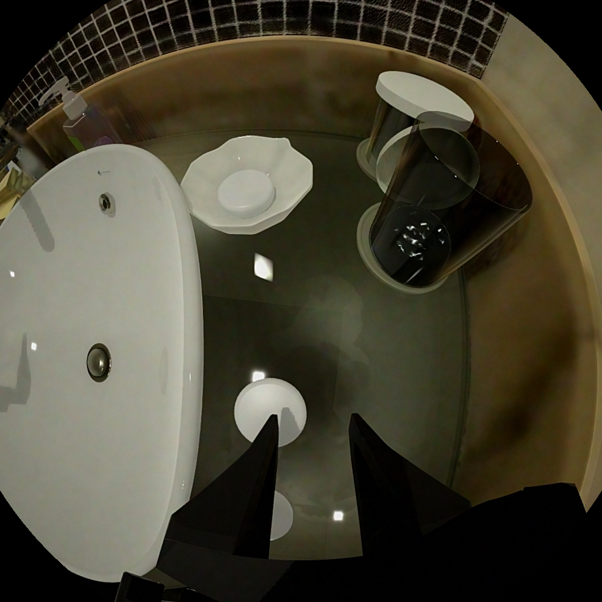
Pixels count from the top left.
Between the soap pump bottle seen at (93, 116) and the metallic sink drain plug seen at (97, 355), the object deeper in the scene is the metallic sink drain plug.
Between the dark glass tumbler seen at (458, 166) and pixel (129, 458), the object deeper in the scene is pixel (129, 458).
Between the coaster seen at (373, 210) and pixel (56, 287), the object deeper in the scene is pixel (56, 287).
